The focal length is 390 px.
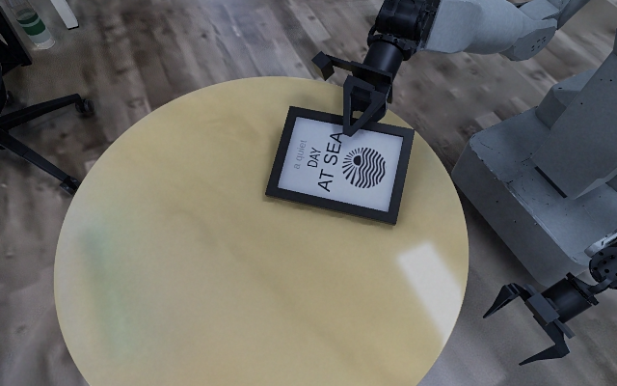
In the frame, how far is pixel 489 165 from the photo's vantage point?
1207 mm

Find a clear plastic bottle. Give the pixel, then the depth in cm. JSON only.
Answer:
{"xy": [44, 36], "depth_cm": 184.1}

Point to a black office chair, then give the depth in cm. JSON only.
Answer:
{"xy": [10, 141], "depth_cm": 139.2}

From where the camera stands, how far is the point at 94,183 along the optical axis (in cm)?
63.9

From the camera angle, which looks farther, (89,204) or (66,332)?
(89,204)

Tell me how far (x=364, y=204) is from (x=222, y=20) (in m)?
1.74

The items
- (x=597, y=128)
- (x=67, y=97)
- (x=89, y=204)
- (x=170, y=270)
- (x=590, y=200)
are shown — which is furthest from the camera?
(x=67, y=97)

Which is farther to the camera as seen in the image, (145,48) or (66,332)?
(145,48)

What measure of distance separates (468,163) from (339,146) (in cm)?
81.5

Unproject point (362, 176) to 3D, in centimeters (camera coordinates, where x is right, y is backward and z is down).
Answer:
(8.4, -60.6, -2.6)

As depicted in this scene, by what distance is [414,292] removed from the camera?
0.54 metres

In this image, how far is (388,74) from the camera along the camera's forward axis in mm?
571

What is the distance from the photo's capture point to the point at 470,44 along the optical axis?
72.8 cm

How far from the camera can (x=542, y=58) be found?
1822 millimetres

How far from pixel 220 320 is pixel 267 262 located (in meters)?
0.10

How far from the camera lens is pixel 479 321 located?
121.4cm

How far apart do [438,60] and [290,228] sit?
5.036 ft

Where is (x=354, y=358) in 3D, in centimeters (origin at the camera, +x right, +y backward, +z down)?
(5.8, -49.9, 21.0)

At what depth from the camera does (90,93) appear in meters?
1.74
